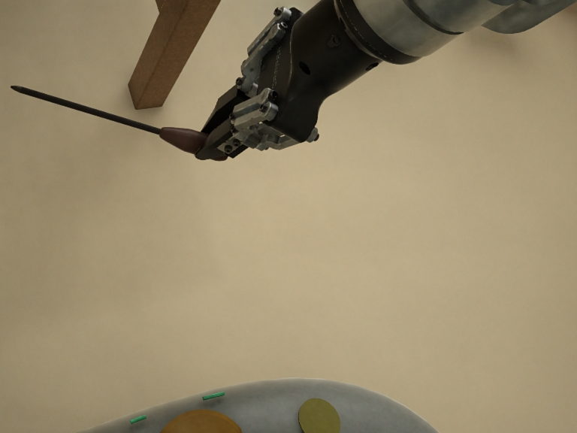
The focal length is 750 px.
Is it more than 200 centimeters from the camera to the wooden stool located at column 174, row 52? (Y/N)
N
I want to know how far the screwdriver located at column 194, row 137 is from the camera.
53.8 centimeters
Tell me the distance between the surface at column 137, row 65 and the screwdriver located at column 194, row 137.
37.4 centimeters
